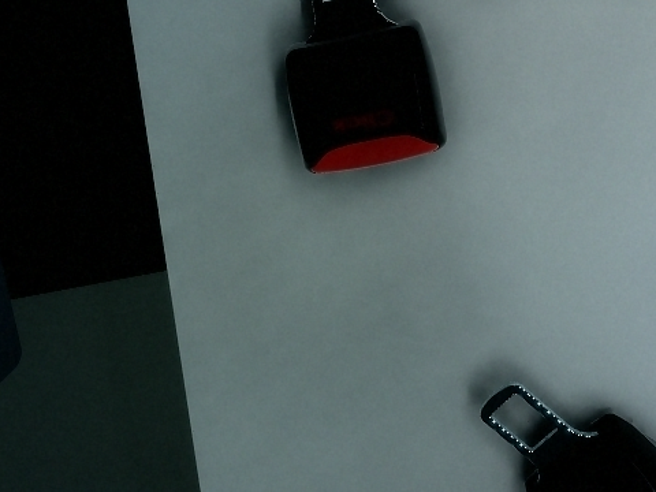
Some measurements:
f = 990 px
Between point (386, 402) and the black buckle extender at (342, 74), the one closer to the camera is the black buckle extender at (342, 74).
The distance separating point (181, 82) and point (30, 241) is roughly 436 millimeters.
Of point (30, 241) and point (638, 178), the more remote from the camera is point (30, 241).
